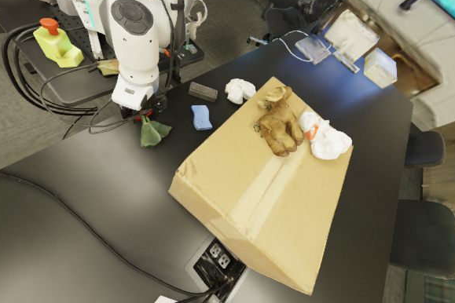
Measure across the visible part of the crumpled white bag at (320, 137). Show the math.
Actual size ≈ 13.9 cm
Edge pixels: (299, 120), (340, 153)
Size in pixels = √((340 − 299)² + (153 − 120)²) = 53 px
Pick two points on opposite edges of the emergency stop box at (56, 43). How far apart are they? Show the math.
Actual size ≈ 8.5 cm
Edge pixels: (45, 54), (66, 36)
Size in pixels = √((66 − 45)² + (54 − 36)²) = 28 px
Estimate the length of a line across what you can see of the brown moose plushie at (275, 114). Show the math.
Actual size ≈ 18.3 cm
Edge pixels: (270, 91), (286, 156)
Size in pixels = √((286 − 270)² + (156 − 91)²) = 67 px
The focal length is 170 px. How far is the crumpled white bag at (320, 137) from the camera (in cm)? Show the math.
Distance from the camera = focal length × actual size / size in pixels = 170 × 13.9 / 53 = 44.6 cm
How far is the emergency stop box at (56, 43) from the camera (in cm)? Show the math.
Distance from the camera = focal length × actual size / size in pixels = 170 × 8.5 / 28 = 51.6 cm
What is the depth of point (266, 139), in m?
0.430
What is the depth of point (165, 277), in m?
0.464
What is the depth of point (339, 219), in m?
0.750
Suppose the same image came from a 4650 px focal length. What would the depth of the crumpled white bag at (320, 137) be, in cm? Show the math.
Distance from the camera = focal length × actual size / size in pixels = 4650 × 13.9 / 53 = 1219.5 cm
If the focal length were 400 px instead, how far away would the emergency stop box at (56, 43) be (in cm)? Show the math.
Distance from the camera = focal length × actual size / size in pixels = 400 × 8.5 / 28 = 121.4 cm
